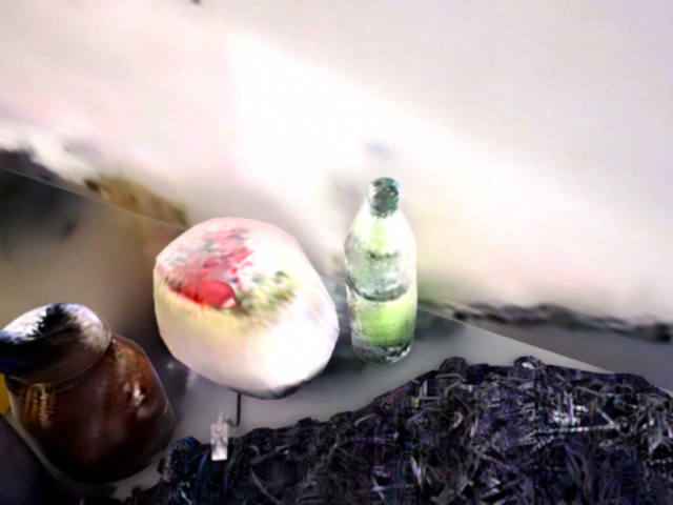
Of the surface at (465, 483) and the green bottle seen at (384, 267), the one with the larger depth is the green bottle seen at (384, 267).
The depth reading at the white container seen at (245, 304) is 0.621 m.
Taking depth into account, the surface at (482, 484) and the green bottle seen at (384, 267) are 0.201 m apart.
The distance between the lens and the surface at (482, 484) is 0.545 m.
